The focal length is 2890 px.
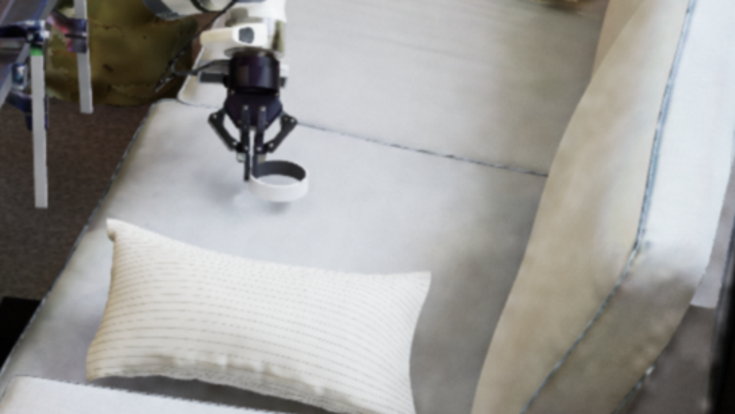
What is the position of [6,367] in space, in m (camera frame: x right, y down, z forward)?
(-0.467, 0.207, 3.727)

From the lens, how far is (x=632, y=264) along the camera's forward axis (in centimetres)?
332.7

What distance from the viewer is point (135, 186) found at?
13.673 feet

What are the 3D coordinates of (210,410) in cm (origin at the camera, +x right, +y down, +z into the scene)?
(-19.2, 24.8, 352.0)

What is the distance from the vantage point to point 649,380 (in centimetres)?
341.3

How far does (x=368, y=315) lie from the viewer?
368.2cm

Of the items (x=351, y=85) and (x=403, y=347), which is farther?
(x=351, y=85)

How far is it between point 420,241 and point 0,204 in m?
1.08

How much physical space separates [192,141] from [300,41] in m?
0.36

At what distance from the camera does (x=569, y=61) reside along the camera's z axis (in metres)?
4.63

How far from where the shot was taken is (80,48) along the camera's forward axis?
4.01 m

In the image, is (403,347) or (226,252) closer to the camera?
(403,347)

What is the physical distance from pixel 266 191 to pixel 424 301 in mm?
306

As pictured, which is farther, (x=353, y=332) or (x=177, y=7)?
(x=177, y=7)

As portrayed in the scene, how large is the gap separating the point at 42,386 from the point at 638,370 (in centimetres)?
74.1

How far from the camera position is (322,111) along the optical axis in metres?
4.39

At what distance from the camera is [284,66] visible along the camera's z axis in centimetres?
420.5
